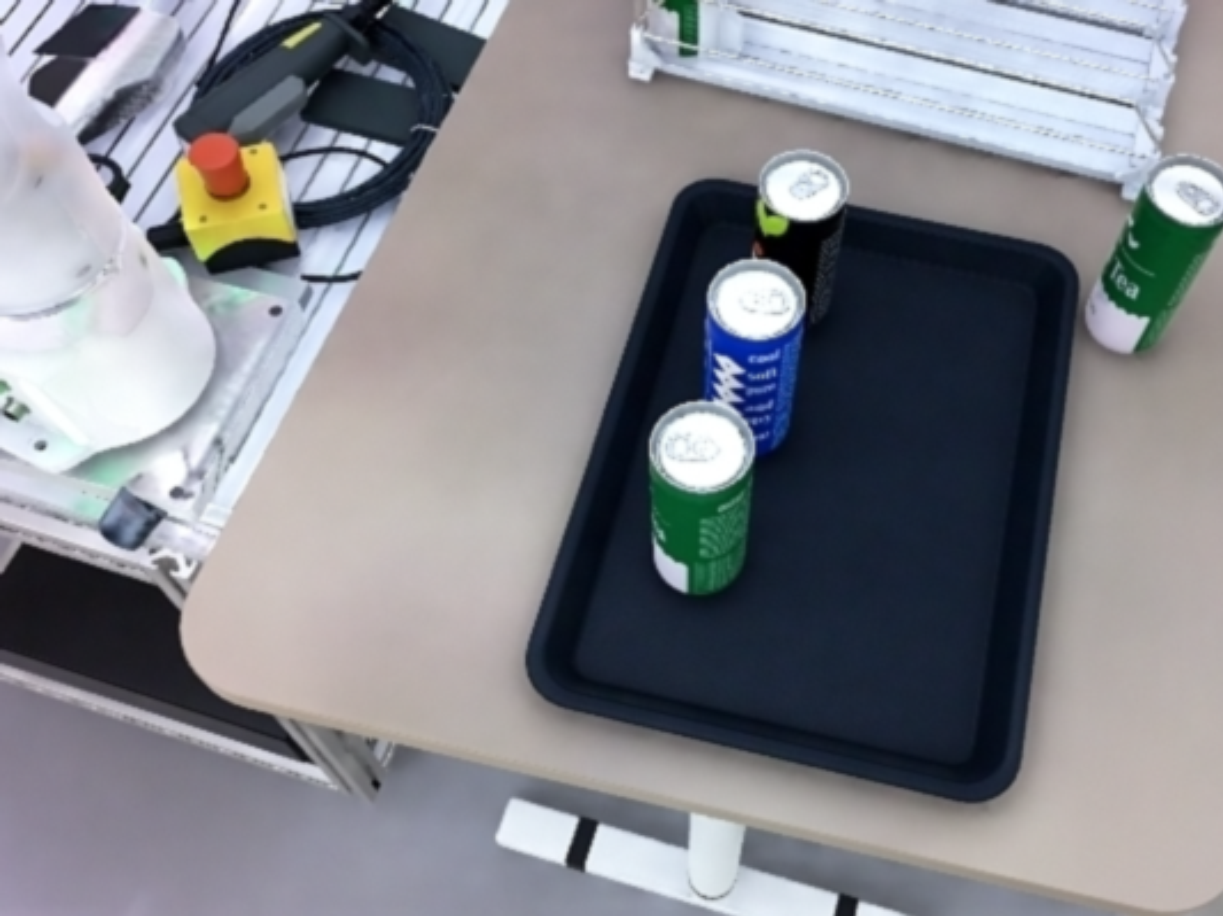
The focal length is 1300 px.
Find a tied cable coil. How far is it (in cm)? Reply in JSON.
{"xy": [398, 171], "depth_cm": 107.3}
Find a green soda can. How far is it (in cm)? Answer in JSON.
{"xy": [1185, 219], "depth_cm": 73.5}
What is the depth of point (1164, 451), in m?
0.813
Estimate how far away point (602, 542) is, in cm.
76.1
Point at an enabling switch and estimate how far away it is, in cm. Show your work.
Pixel: (239, 115)
Opposite edges: (268, 50), (305, 103)
Span in pixels = √((305 − 268)² + (103 − 50)²) = 65 px
True span ≈ 5.4 cm
Depth = focal length × true span ÷ span in pixels = 1300 × 5.4 ÷ 65 = 108.0 cm
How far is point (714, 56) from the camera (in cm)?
94.4
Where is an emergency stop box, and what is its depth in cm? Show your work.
Pixel: (228, 182)
Opposite edges: (201, 135), (230, 270)
Span in pixels = √((230 − 201)² + (270 − 135)²) = 138 px
True span ≈ 10.7 cm
Depth = focal length × true span ÷ span in pixels = 1300 × 10.7 ÷ 138 = 100.8 cm
